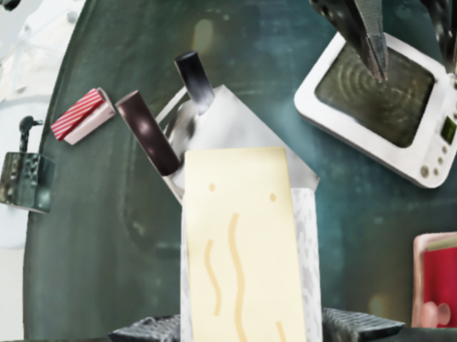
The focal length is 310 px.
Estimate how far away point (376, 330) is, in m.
0.057
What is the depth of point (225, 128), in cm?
20.6
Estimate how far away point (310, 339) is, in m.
0.069
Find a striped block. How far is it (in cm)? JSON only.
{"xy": [72, 120], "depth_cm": 32.1}
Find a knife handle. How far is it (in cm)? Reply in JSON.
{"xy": [185, 63], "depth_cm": 17.9}
